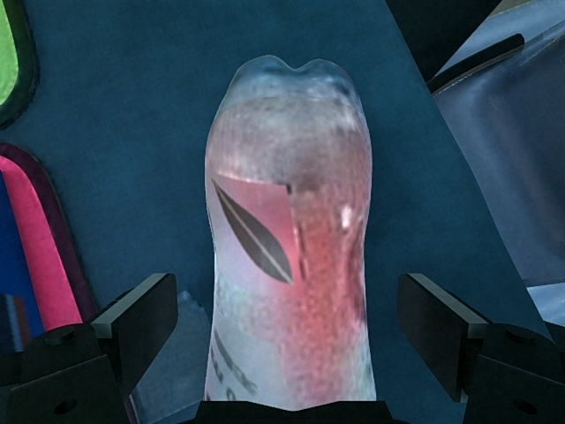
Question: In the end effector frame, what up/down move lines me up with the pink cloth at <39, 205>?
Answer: Approximately 3.0 cm up.

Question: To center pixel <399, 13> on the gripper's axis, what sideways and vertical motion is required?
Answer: The offset is 10.9 cm right and 19.5 cm up.

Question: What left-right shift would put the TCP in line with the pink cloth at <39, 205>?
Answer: About 12.9 cm left, I think.

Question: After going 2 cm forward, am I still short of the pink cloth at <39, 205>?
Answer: yep

